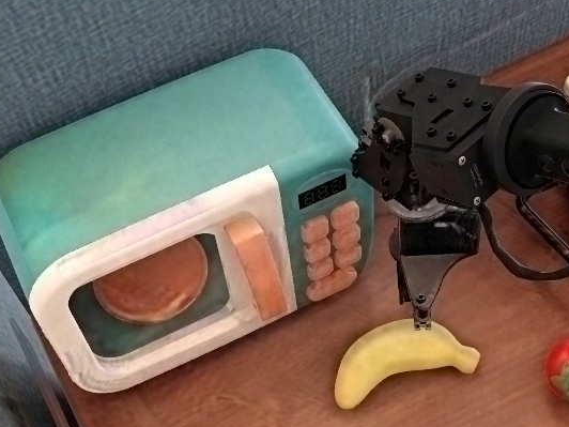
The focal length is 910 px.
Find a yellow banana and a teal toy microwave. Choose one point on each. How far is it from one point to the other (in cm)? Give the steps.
Yellow banana: pixel (368, 366), depth ≈ 58.2 cm
Teal toy microwave: pixel (235, 191), depth ≈ 50.9 cm
Offset in the image plane ≈ 13.1 cm
Depth offset = 58.2 - 50.9 = 7.3 cm
Straight-line distance = √(offset in the image plane² + depth offset²) = √(13.1² + 7.3²) = 15.0 cm
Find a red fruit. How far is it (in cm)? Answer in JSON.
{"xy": [568, 361], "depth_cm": 55.6}
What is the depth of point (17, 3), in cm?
48.6
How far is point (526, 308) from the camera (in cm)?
62.1
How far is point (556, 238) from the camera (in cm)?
59.6
